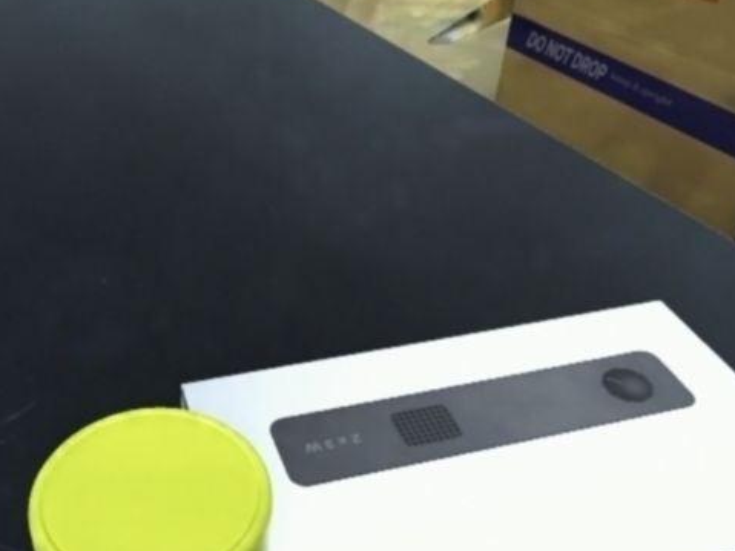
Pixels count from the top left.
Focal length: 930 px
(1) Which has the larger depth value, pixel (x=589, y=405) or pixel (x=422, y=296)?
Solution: Pixel (x=422, y=296).
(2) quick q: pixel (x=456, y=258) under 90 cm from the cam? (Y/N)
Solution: Y.
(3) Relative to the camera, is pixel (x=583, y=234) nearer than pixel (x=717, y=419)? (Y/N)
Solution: N.
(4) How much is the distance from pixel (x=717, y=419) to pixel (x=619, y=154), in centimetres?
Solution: 136.9 cm.
